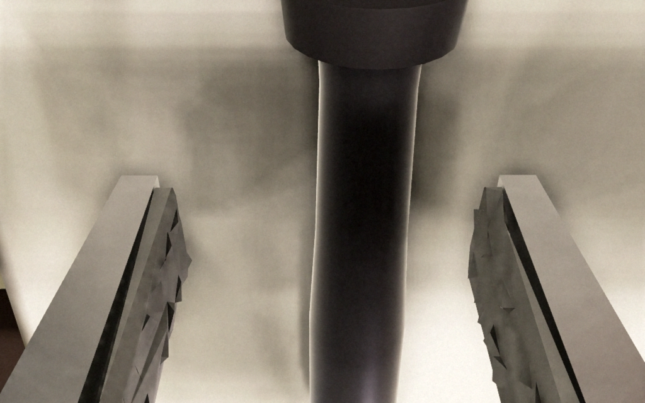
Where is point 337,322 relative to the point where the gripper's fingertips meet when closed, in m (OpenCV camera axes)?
(0.001, 0.012, 0.003)

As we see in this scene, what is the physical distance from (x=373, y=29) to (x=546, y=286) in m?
0.030

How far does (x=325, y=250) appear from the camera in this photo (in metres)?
0.079

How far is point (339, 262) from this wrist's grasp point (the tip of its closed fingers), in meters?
0.005

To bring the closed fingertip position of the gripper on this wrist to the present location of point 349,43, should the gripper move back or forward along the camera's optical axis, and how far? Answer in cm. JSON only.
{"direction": "back", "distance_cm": 2.4}

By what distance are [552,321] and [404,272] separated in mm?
27

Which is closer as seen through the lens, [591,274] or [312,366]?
[591,274]

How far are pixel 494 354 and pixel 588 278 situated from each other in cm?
1.4

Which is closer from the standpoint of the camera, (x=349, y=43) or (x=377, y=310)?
(x=349, y=43)

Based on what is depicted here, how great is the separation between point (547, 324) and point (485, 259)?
0.049 ft

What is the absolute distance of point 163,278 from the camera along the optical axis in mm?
70

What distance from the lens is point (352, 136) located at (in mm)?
67

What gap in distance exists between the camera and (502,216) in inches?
2.81

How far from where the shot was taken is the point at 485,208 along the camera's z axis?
7.5 cm

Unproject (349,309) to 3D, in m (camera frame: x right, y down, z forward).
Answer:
(0.004, 0.014, 0.082)

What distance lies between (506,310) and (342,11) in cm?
3.4

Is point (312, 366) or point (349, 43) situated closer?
point (349, 43)

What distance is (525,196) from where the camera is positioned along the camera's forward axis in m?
0.074

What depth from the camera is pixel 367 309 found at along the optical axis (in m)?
0.082

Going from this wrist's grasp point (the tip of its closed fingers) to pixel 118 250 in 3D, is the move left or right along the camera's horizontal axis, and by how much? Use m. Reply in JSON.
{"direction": "left", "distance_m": 0.022}

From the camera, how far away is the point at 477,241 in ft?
0.257

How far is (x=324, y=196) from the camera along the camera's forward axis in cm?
7.5

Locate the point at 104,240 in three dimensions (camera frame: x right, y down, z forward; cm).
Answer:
(-2.3, 0.4, 6.7)

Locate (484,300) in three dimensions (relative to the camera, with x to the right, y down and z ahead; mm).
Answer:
(19, 12, 75)
